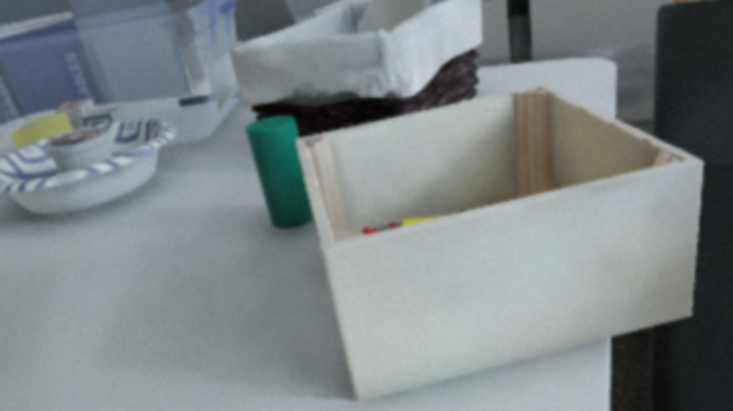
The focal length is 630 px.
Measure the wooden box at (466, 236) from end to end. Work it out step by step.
Real size ≈ 13.0 cm
Edge pixels: (325, 270), (701, 182)
Apparent size = sqrt((701 - 325)^2 + (270 - 182)^2) = 386 px
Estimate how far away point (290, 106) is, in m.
0.470
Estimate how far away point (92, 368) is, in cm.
27.9
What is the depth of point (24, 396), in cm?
26.9
